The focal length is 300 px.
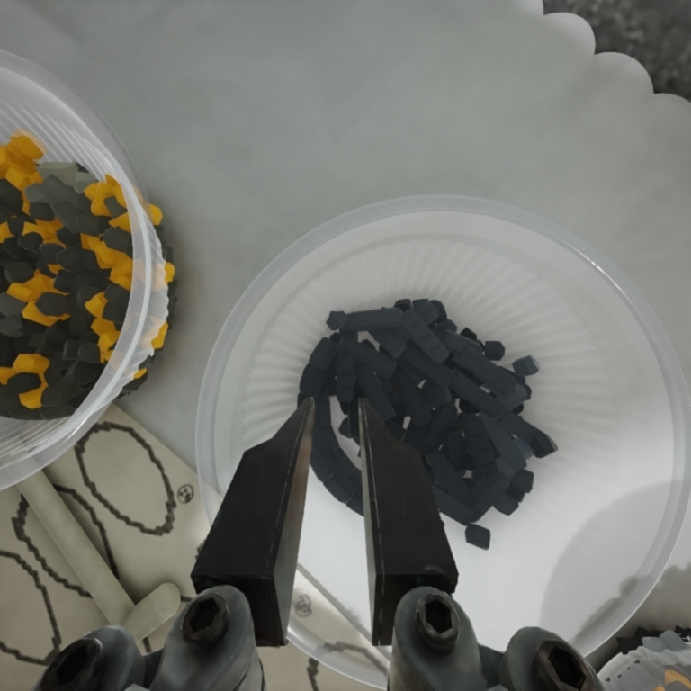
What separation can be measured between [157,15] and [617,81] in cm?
23.8

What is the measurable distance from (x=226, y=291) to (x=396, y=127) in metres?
0.119

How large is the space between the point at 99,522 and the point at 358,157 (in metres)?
0.217

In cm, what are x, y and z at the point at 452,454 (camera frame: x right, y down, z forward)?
(4.6, 4.7, 12.7)

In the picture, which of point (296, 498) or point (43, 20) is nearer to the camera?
point (296, 498)

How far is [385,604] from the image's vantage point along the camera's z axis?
0.047 m

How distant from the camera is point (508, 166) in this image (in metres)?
0.148

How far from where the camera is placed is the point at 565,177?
0.148 m

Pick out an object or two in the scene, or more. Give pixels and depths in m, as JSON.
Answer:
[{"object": "cream mallet", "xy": [118, 609], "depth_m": 0.128}, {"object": "clear bowl", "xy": [103, 153], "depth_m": 0.103}]

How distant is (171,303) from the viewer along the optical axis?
0.421 feet

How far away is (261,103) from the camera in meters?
0.150

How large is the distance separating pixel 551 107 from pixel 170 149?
19.4 cm

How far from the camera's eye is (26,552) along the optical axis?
5.49 inches

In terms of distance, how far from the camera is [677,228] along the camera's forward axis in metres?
0.147

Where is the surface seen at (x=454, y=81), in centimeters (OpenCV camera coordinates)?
(5.6, -13.4, 15.0)

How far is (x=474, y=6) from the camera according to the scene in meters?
0.152

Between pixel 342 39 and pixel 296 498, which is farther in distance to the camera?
pixel 342 39
